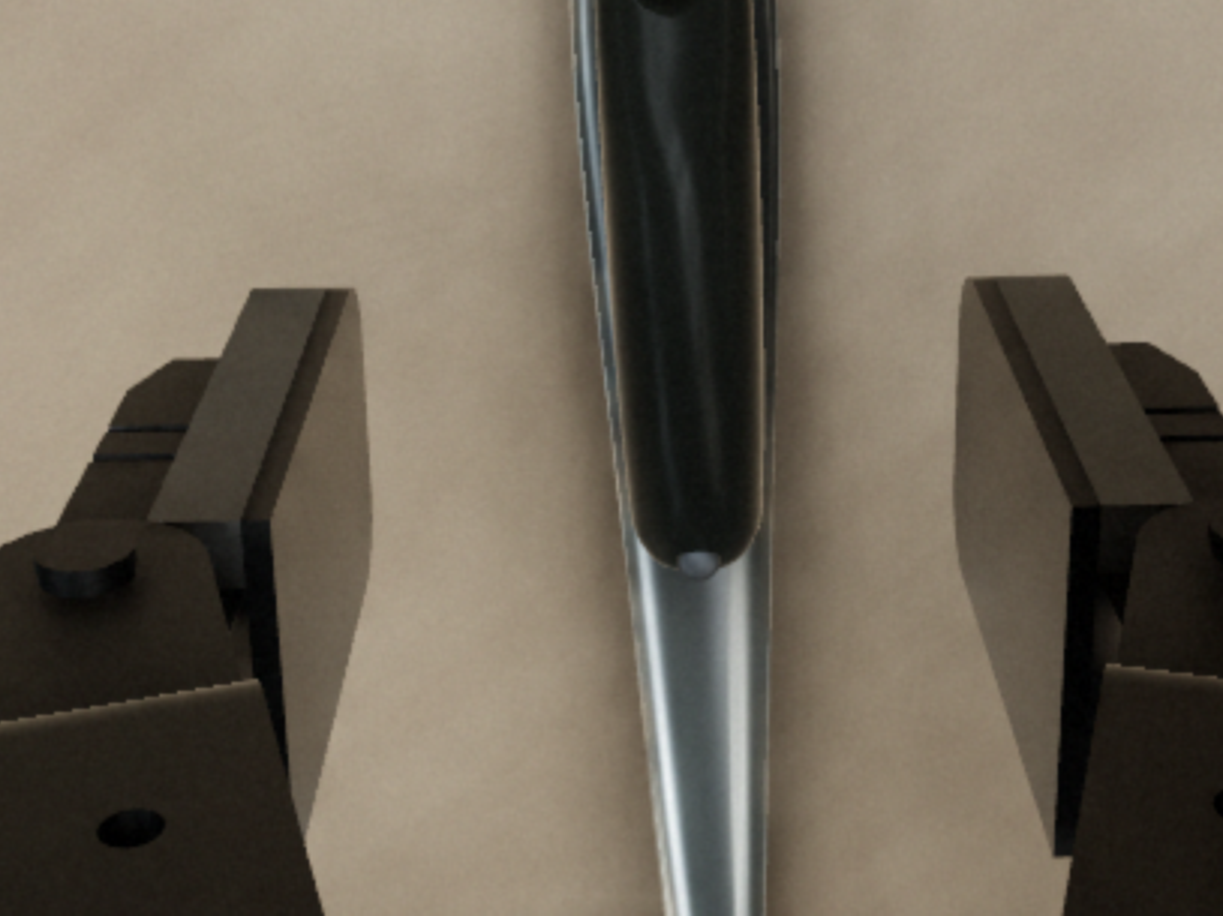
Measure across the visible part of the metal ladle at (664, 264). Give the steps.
Physical size ~ 1.9 cm
Edges: (592, 268), (777, 259)
Apparent size = sqrt((777 - 592)**2 + (268 - 259)**2) = 185 px
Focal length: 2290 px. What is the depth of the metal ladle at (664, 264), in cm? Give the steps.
Distance from the camera = focal length * physical size / apparent size = 2290 * 1.9 / 185 = 23.5 cm
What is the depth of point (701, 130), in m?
0.22
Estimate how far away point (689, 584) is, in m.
0.24
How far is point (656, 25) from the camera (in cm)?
21.6
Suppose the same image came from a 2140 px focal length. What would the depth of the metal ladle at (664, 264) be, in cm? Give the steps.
Distance from the camera = focal length * physical size / apparent size = 2140 * 1.9 / 185 = 22.0 cm
